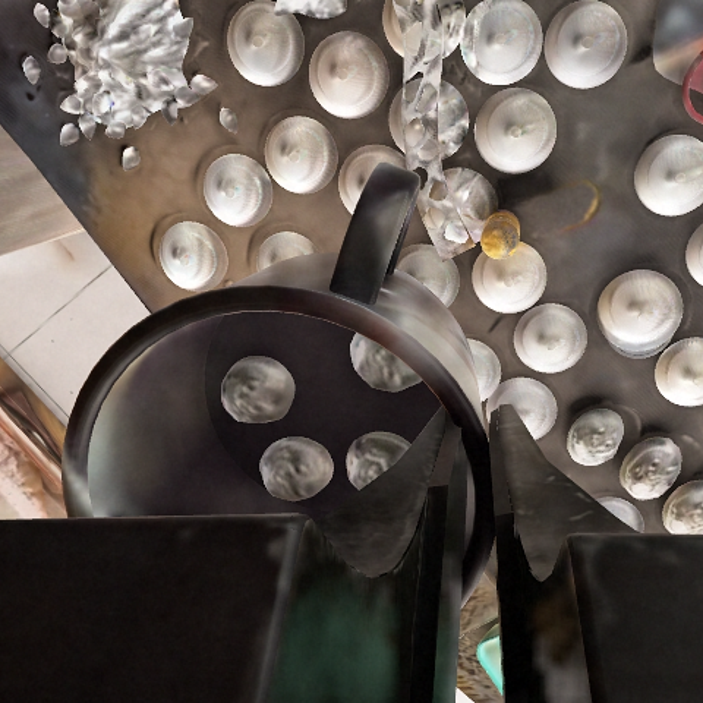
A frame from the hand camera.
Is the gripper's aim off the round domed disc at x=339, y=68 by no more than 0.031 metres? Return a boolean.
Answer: False
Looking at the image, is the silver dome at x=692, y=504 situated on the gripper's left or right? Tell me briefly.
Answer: Right for the silver dome at x=692, y=504.
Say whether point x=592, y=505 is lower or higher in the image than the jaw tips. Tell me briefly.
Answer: Point x=592, y=505 is lower in the image.
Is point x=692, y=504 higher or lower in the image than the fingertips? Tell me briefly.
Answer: In the image, point x=692, y=504 appears lower than the fingertips.
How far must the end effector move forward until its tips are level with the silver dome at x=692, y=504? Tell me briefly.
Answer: Around 0.051 metres to go.
